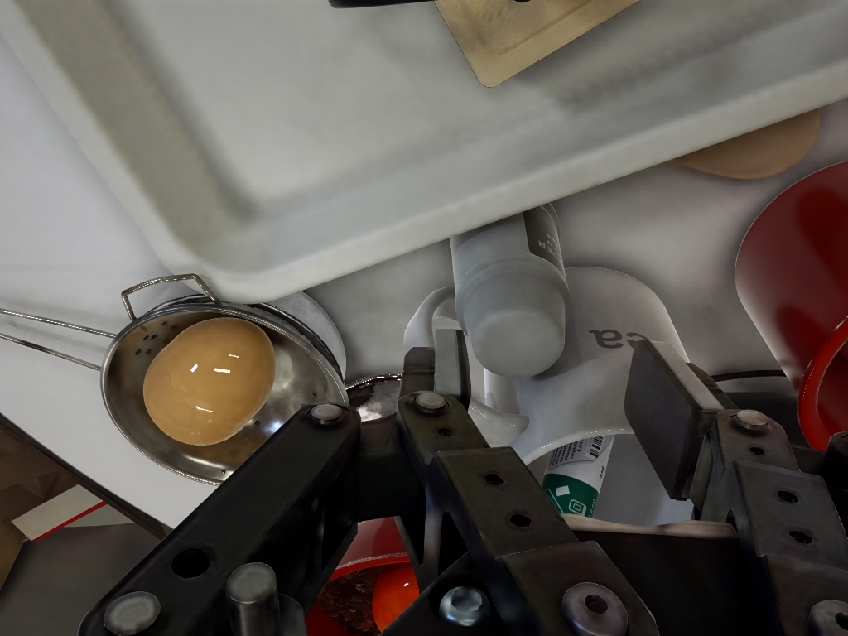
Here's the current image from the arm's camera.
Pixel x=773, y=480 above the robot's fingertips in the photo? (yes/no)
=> no
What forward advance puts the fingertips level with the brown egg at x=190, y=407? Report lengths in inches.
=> approximately 2.6 in
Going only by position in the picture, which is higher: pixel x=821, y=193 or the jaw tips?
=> pixel x=821, y=193
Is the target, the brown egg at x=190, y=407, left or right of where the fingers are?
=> left
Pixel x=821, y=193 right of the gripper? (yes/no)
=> yes
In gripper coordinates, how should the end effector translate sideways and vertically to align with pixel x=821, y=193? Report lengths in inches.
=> right by 4.2 in, up by 1.1 in
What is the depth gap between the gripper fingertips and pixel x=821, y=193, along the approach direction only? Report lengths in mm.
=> approximately 80 mm
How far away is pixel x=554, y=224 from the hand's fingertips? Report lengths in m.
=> approximately 0.096 m
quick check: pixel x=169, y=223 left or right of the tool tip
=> left
